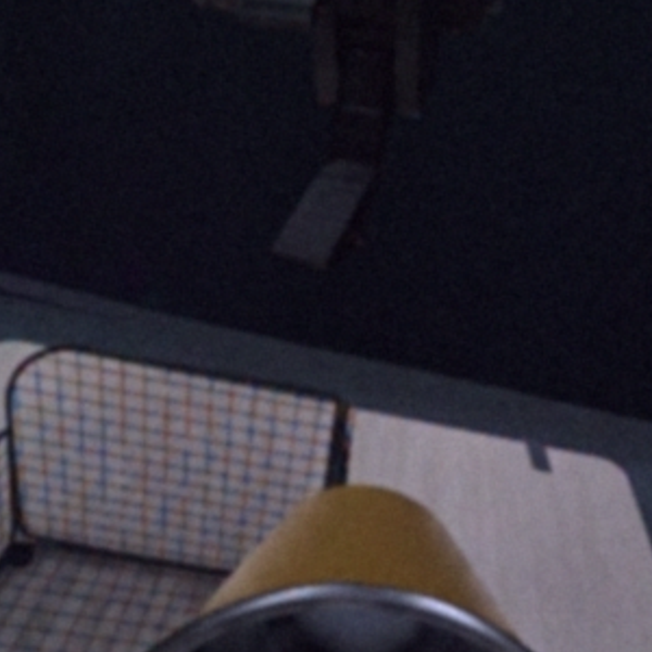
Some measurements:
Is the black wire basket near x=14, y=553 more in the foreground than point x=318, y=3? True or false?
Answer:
false
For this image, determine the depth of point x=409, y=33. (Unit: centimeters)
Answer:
Point x=409, y=33 sits about 33.4 centimeters away.
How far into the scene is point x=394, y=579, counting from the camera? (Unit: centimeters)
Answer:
Approximately 11.8 centimeters.
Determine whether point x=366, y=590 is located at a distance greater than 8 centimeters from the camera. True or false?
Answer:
true
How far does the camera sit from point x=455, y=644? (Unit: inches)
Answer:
Maybe 8.2 inches.
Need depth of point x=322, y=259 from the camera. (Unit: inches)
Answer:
About 12.9 inches.
